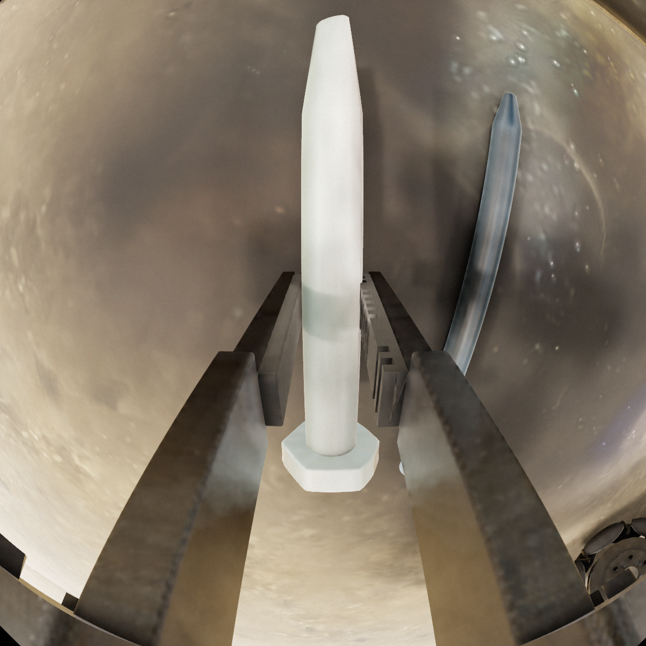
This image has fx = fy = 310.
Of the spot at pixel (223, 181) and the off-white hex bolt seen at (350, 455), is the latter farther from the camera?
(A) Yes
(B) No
B
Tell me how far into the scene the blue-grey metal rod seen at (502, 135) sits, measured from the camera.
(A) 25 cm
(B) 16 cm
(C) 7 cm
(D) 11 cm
D
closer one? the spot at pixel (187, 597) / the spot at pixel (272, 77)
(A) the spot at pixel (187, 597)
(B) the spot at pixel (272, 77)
A
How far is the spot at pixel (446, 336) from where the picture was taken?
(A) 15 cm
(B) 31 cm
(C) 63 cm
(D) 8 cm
A
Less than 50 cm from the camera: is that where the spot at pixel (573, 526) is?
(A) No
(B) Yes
B
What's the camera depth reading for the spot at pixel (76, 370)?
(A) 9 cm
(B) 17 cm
B
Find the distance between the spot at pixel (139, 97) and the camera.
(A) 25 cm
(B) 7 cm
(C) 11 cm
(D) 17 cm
C
